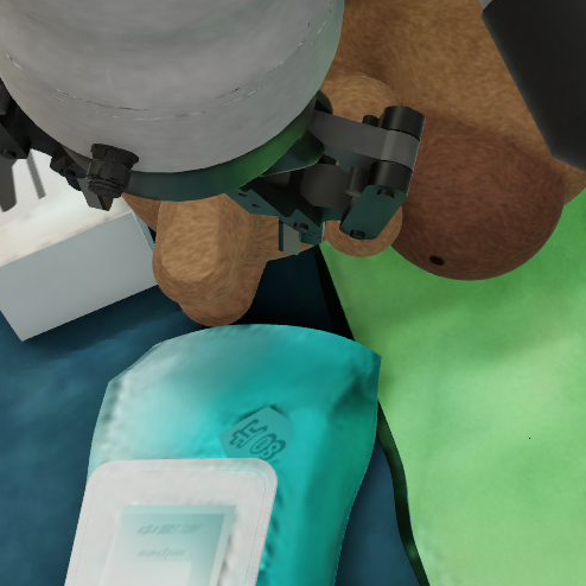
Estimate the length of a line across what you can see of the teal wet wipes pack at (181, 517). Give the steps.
True span ~ 9.8 cm
Edges: (83, 498), (340, 550)
Apparent span = sqrt((340 - 83)**2 + (550 - 498)**2) = 262 px
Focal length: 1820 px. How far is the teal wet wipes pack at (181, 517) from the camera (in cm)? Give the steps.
Distance = focal length * true span / apparent span = 1820 * 9.8 / 262 = 68.1 cm
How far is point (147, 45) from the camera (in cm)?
36.8
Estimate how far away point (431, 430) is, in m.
0.711
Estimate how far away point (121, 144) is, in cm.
41.8
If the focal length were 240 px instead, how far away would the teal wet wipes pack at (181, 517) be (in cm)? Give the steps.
Distance = focal length * true span / apparent span = 240 * 9.8 / 262 = 9.0 cm
